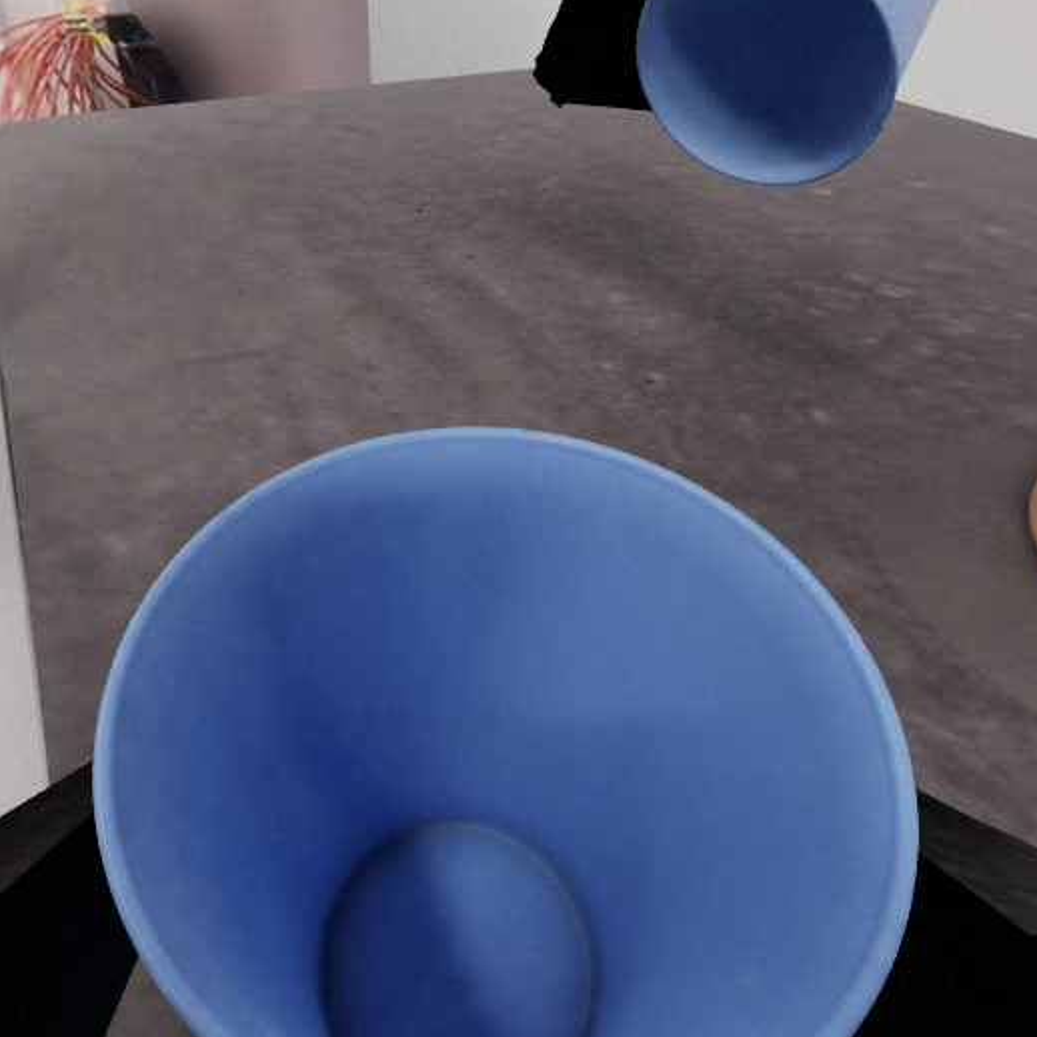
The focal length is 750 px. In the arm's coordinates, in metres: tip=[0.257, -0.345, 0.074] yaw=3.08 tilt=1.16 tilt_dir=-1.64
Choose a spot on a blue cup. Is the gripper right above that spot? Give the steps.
Blue cup: at (391, 775)
Where the gripper would land: (457, 889)
Gap right in the picture ≈ -0.014 m
Gap up in the picture ≈ 0.013 m
Picture right, in the arm's axes = (cos(yaw), sin(yaw)) = (cos(3.08), sin(3.08)) = (-0.998, 0.062)
Picture up, in the arm's axes = (-sin(yaw), cos(yaw)) = (-0.062, -0.998)
Move = gap right × picture right + gap up × picture up = -0.014 × (-0.998, 0.062) + 0.013 × (-0.062, -0.998) = (0.013, -0.014) m
Goal = tip + move = (0.257, -0.345) + (0.013, -0.014) = (0.270, -0.359) m
Length of the move = √(0.013² + (-0.014)²) = 0.019 m
Lined up (within 0.02 m)? 0.019 < 0.02, so yes
